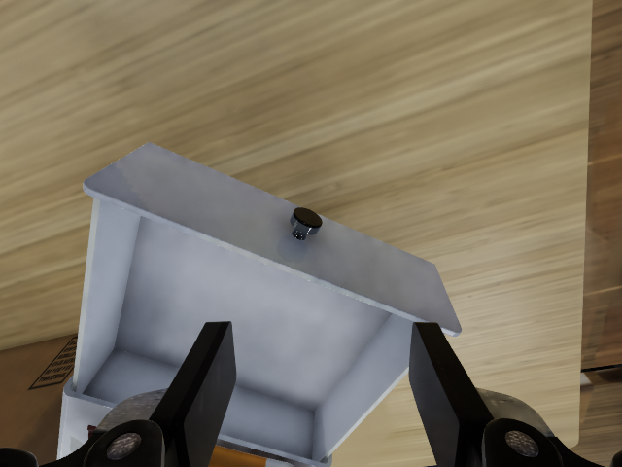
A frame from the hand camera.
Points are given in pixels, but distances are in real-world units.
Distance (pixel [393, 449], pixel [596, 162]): 45.1 centimeters
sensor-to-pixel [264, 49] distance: 23.8 centimeters
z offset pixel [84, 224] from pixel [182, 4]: 9.6 centimeters
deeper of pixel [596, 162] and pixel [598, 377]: pixel [598, 377]
